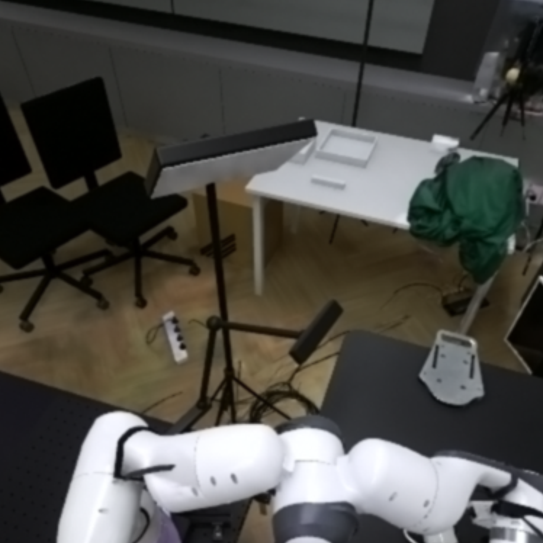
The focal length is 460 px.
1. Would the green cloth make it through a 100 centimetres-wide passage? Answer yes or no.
yes
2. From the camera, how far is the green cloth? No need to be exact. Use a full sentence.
The depth of the green cloth is 186 centimetres.
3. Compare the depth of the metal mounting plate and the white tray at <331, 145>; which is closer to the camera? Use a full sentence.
Between the metal mounting plate and the white tray at <331, 145>, the lens is nearest to the metal mounting plate.
